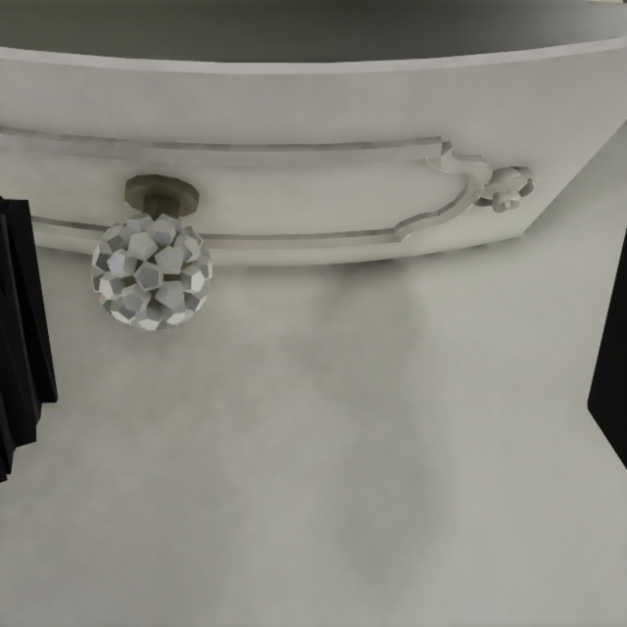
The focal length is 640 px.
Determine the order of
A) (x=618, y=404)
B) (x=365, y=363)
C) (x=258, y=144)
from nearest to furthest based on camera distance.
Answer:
1. (x=618, y=404)
2. (x=258, y=144)
3. (x=365, y=363)

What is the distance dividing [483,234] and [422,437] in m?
0.05

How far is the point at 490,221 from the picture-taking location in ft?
0.49

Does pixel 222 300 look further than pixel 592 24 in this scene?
Yes

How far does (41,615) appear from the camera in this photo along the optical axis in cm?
13.8

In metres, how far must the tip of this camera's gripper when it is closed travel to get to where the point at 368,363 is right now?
0.08

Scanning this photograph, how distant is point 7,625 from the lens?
0.449 feet

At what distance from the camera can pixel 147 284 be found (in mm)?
107

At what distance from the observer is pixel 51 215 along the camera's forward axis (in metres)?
0.14

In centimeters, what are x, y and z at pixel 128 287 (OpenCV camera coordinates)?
(-3.1, -0.4, 10.9)

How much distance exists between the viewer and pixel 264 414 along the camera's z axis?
0.497 ft

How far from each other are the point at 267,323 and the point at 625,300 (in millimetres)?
95

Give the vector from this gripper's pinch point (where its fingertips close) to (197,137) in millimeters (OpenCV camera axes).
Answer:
(-20, -28, 21)

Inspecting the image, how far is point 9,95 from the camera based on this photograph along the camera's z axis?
95 mm

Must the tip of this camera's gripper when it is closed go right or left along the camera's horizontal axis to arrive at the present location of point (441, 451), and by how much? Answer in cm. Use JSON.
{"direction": "right", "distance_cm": 2.9}

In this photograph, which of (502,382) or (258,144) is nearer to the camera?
(258,144)

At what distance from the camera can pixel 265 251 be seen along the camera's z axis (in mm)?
150

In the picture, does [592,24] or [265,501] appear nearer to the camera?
[592,24]

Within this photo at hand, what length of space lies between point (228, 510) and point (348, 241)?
6.7 centimetres

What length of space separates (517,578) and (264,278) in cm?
9.2

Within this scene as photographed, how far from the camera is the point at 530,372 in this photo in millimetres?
157

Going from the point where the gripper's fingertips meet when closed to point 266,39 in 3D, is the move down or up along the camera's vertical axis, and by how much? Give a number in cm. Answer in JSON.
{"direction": "up", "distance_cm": 3.7}

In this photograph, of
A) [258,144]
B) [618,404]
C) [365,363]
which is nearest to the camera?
[618,404]

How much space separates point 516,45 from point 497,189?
0.128 feet

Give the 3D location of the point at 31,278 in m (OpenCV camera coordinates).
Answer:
(-0.035, -0.004, 0.079)

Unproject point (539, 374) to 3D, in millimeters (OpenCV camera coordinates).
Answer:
(56, 15, 157)

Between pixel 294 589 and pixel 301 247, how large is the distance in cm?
7.6
